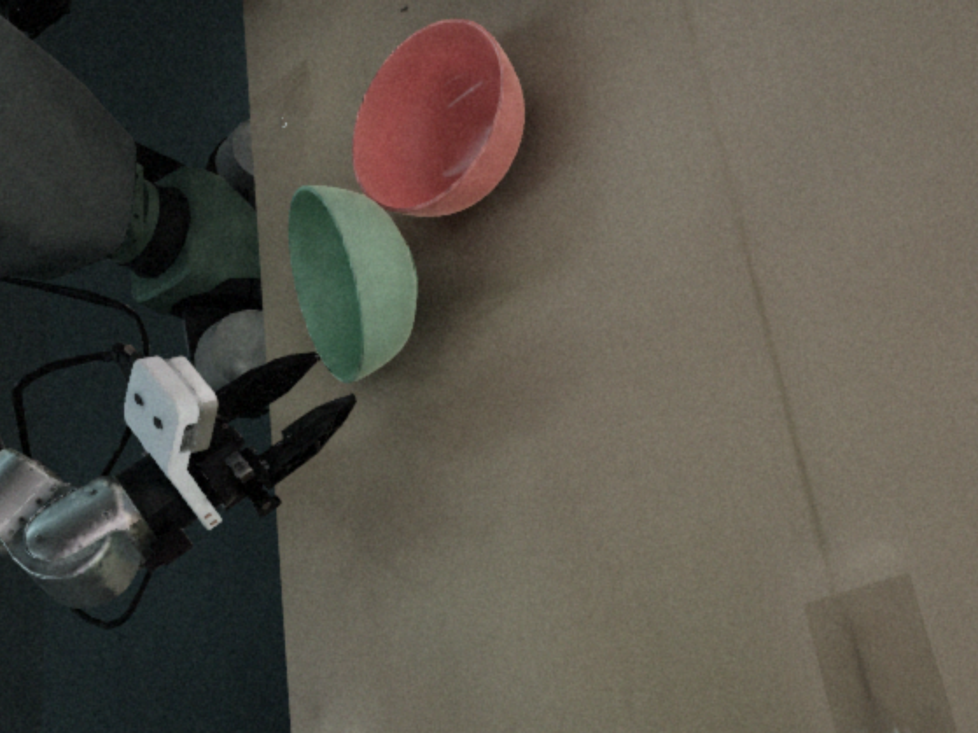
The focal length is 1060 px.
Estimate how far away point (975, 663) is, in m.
0.477
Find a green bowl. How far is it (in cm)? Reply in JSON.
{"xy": [336, 296], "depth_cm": 77.1}
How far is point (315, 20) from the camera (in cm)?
88.7
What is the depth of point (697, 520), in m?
0.576
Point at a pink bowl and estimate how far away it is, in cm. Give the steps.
Position in the image: (452, 147)
Edge pixels: (396, 213), (487, 30)
Span in the image = √((487 − 396)² + (213 − 30)²) = 204 px
Actual span ≈ 13.1 cm
Depth = focal length × actual span ÷ span in the image = 1060 × 13.1 ÷ 204 = 68.1 cm
